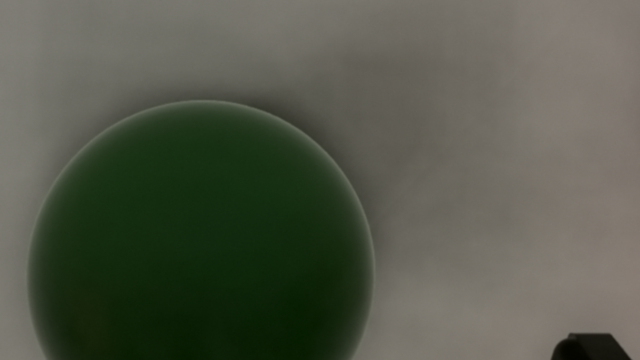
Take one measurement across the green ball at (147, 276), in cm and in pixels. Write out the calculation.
Actual span ~ 4.1 cm
Edge pixels: (25, 276), (374, 276)
Span in pixels = 374 - 25 = 349 px
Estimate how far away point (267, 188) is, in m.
0.09
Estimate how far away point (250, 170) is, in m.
0.09
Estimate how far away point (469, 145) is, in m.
0.13
